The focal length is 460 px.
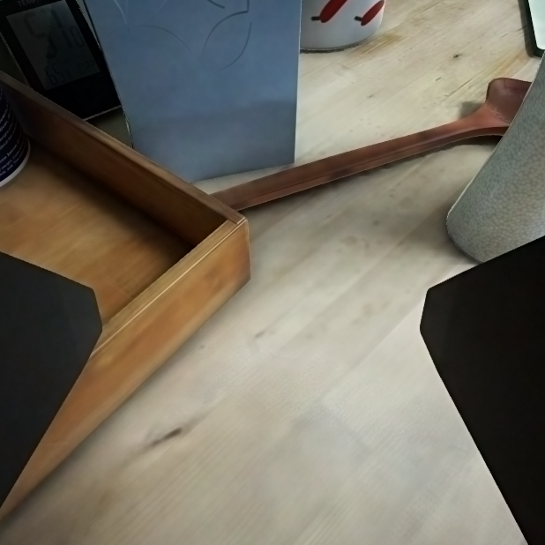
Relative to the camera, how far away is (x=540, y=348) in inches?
2.44

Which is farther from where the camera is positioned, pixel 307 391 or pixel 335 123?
pixel 335 123

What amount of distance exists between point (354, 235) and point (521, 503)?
236 mm

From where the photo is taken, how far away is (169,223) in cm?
28.1

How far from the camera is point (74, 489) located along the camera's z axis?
0.21 m

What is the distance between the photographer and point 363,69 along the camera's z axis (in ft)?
1.35

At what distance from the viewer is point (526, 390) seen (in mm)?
65

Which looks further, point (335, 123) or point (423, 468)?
point (335, 123)

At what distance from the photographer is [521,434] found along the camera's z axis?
6.7 centimetres

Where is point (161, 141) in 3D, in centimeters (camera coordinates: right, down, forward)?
(-6.9, -8.1, 28.9)

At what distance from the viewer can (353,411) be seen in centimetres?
22.7

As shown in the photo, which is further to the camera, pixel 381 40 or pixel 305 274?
pixel 381 40

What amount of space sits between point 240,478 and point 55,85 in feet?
1.00

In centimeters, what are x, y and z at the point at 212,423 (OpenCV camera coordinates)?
(-2.9, 7.3, 22.4)

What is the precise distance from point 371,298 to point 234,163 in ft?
0.44

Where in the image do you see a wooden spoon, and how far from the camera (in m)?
(492, 116), 0.343 m

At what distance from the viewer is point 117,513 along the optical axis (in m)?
0.20

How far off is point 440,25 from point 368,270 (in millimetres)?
323
